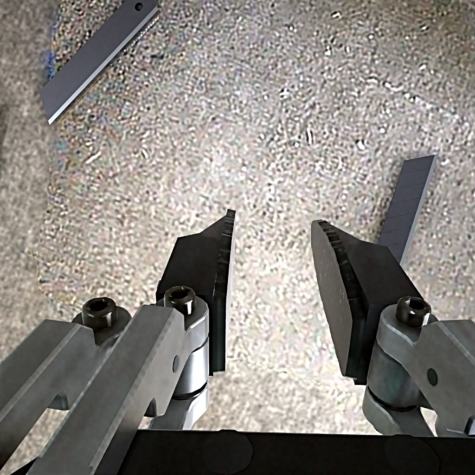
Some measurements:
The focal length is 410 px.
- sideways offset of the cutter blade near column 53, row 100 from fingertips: left 126 millimetres
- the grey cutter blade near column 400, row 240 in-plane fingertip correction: right 81 millimetres, down 48 millimetres
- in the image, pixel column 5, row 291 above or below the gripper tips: below
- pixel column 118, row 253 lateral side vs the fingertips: left
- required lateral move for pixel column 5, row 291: left
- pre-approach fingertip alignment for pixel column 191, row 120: left 43 millimetres, up 15 millimetres
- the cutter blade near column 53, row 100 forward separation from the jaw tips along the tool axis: 126 millimetres
